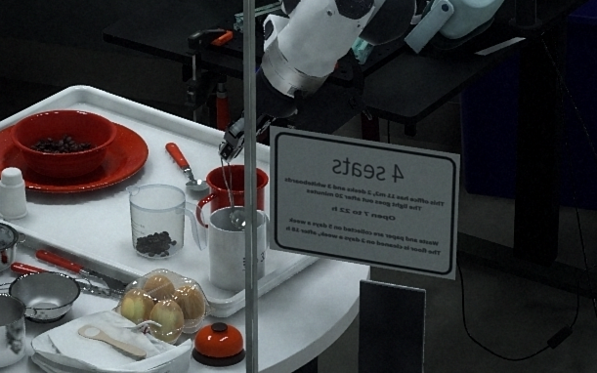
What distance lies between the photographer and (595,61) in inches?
216.60

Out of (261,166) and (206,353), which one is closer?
(206,353)

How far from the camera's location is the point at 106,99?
14.376 feet

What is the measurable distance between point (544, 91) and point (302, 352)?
161.3 cm

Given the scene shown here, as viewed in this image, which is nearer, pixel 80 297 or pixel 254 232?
pixel 254 232

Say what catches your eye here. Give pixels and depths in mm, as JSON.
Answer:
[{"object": "clear measuring jug", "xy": [164, 207], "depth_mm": 3976}, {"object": "white cloth", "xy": [63, 359], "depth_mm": 3607}, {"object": "steel pot", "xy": [2, 338], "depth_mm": 3648}]

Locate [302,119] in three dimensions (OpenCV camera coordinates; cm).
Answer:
(0.5, -9.0, 365.4)

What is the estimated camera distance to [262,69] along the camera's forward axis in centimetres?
368.6

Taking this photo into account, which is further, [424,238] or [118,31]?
[118,31]

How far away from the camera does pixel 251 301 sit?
289.4 centimetres

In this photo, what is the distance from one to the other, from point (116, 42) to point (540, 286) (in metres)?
1.270

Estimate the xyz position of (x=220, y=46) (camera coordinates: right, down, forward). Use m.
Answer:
(-0.127, -0.227, 4.426)

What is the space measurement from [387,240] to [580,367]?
2363 mm

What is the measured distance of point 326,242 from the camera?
283.6 cm

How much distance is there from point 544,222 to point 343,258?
252.9cm

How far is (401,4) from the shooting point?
3683 millimetres

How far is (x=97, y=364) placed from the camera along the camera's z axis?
3603 mm

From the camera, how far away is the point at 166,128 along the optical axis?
170.13 inches
